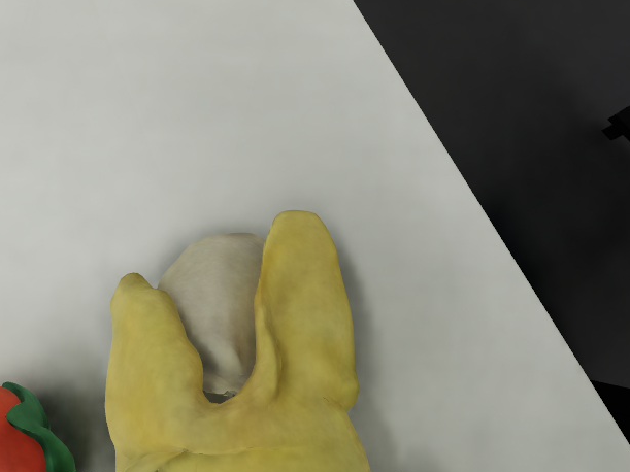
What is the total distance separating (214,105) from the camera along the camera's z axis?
0.454ft

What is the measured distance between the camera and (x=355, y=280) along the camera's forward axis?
13.6cm

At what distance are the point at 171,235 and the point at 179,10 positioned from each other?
11.1 centimetres

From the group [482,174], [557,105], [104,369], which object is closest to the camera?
[104,369]

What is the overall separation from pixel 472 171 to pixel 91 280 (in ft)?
3.73

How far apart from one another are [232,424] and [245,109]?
4.75 inches

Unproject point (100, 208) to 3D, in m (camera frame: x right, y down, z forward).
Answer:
(-0.089, -0.011, 0.119)

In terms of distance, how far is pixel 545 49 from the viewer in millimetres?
1250

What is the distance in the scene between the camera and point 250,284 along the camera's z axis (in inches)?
3.82

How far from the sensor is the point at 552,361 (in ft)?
0.48

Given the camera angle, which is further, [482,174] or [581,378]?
[482,174]

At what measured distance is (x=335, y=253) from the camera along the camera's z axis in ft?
0.34

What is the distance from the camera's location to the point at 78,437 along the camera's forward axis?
4.06 inches

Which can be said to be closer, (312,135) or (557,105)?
(312,135)

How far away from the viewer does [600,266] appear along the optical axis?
1.11 meters

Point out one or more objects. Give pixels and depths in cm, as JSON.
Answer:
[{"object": "yellow toy", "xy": [192, 440], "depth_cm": 6.2}]

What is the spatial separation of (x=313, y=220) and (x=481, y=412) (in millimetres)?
93

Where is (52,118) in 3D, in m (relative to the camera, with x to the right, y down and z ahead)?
(-0.116, -0.052, 0.121)
